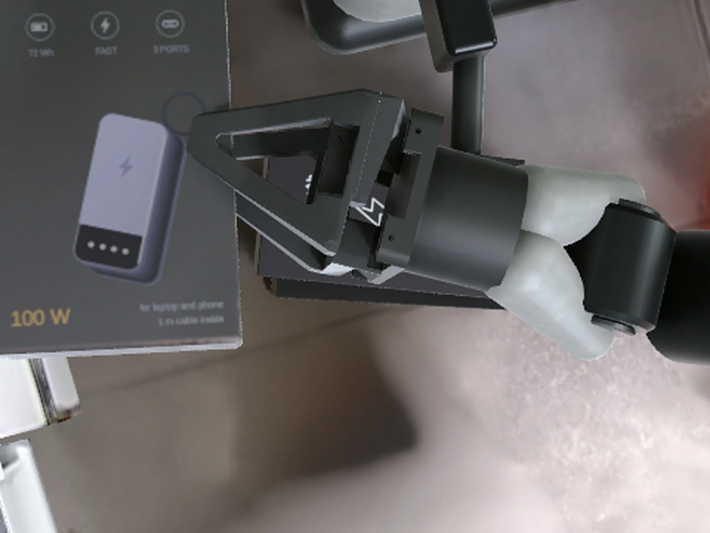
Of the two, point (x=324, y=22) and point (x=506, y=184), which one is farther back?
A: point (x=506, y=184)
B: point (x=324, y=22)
B
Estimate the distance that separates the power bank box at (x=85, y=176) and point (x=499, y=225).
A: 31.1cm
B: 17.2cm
B
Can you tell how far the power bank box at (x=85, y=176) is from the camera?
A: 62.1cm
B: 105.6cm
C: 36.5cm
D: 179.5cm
A
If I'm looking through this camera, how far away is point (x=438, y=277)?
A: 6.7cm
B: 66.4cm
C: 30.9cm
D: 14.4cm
B
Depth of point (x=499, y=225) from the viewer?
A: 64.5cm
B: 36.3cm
A
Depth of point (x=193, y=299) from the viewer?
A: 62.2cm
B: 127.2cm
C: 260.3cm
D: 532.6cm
A
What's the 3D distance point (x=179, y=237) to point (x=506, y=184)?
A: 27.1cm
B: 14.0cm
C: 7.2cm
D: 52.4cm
B
